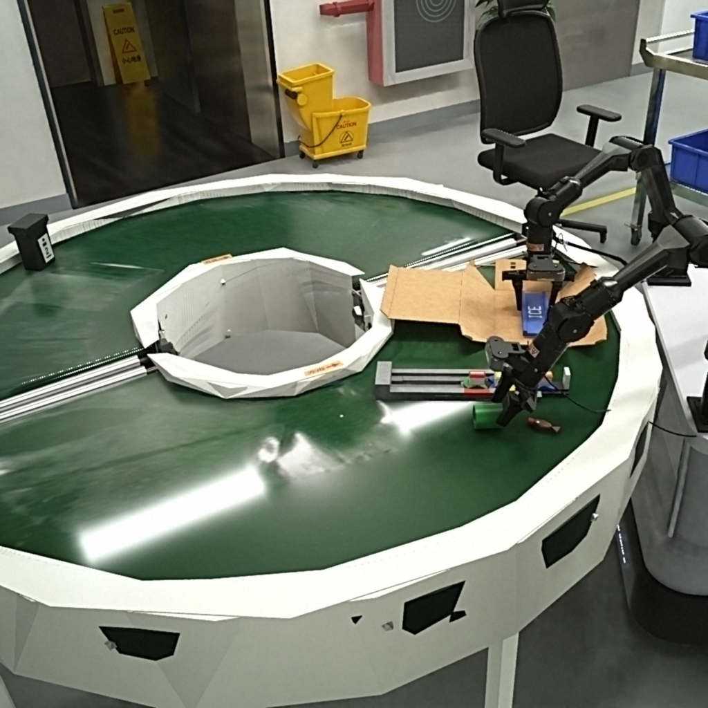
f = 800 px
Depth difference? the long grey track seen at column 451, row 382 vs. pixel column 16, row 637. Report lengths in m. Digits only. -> 0.38
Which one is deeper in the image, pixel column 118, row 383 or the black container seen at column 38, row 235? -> black container seen at column 38, row 235
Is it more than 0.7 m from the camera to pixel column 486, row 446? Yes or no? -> yes
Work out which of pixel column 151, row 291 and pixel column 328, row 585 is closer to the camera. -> pixel column 328, row 585
